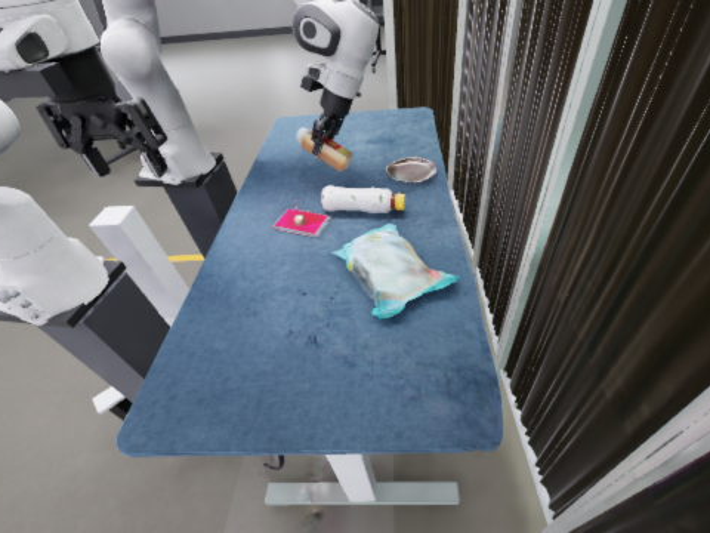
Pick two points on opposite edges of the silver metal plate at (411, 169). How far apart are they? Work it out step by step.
Actual size ~ 14.5 cm
Edges: (386, 170), (437, 170)
Size in the image = 437 - 386 = 51 px
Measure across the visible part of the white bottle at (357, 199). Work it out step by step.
Actual size ~ 18.2 cm
Edges: (321, 198), (394, 201)
Size in the image = sqrt((394 - 321)**2 + (201 - 198)**2) = 73 px
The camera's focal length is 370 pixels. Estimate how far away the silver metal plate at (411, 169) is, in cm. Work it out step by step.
Distance from the camera = focal length * actual size / size in the image = 370 * 14.5 / 51 = 105.2 cm
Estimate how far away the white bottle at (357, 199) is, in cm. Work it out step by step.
Distance from the camera = focal length * actual size / size in the image = 370 * 18.2 / 73 = 92.2 cm
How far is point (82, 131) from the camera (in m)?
0.475
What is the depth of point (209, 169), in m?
1.112
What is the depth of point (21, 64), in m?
0.359
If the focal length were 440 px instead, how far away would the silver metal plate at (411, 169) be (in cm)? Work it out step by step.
Distance from the camera = focal length * actual size / size in the image = 440 * 14.5 / 51 = 125.1 cm
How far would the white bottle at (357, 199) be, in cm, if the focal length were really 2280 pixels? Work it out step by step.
Distance from the camera = focal length * actual size / size in the image = 2280 * 18.2 / 73 = 568.4 cm
